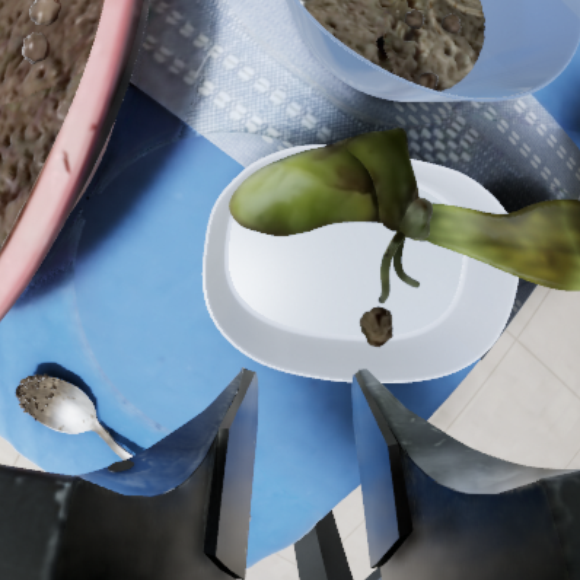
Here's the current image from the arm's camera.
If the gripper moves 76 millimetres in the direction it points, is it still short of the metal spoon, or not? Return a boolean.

false

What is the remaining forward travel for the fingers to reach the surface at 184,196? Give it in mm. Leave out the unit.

133

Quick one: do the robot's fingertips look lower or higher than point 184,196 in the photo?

lower

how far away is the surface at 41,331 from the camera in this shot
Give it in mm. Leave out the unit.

248

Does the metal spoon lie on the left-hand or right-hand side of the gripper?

left

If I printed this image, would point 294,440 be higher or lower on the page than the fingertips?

lower

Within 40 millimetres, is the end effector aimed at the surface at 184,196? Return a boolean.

false

